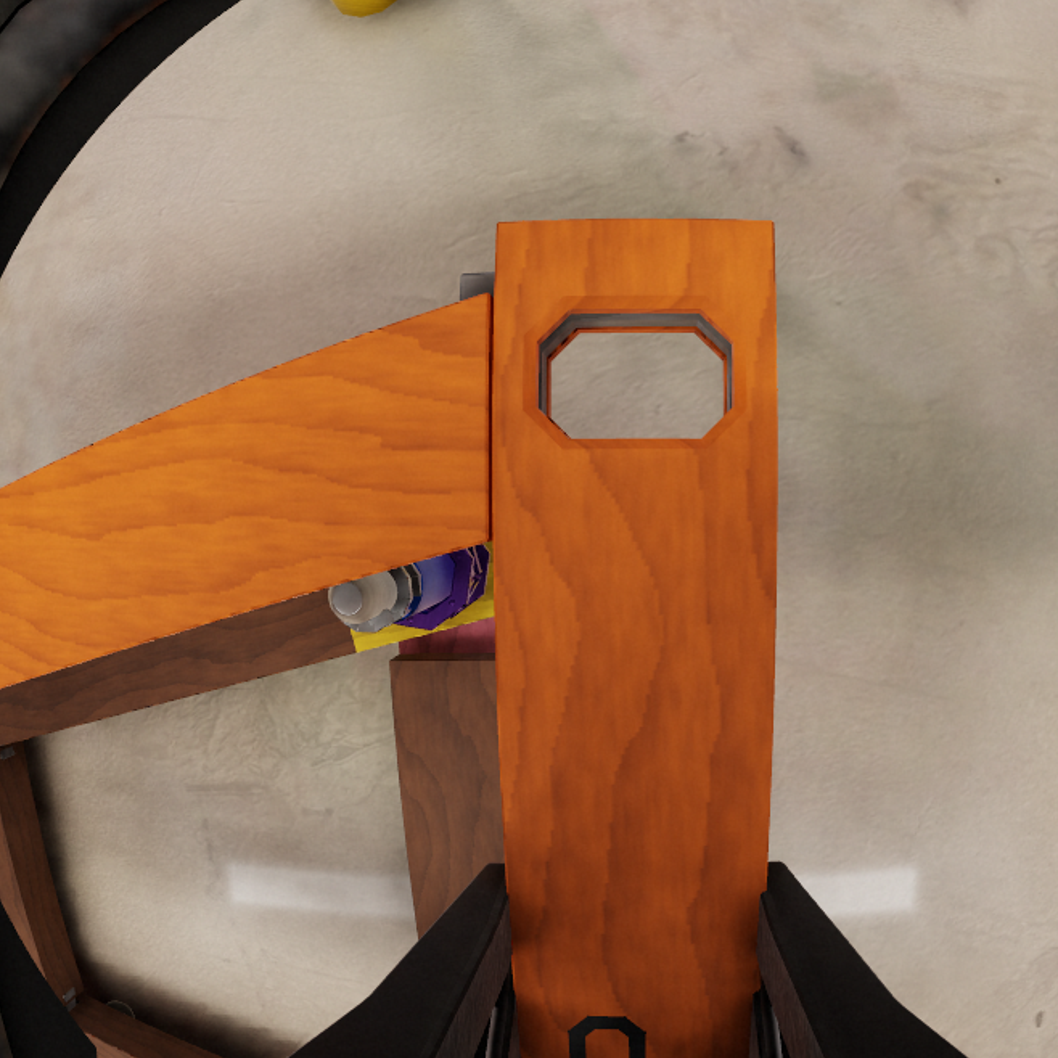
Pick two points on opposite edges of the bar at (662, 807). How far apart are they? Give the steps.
Physical size ≈ 3.0 cm
Endpoints: (501, 807), (769, 807)
Size in pixels = 769 - 501 = 268 px
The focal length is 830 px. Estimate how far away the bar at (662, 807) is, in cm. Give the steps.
Distance from the camera = focal length × physical size / size in pixels = 830 × 3.0 / 268 = 9.3 cm
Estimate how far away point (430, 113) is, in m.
0.18
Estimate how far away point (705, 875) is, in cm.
9.0
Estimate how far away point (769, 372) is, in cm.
8.5
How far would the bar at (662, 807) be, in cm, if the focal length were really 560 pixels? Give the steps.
Distance from the camera = focal length × physical size / size in pixels = 560 × 3.0 / 268 = 6.3 cm
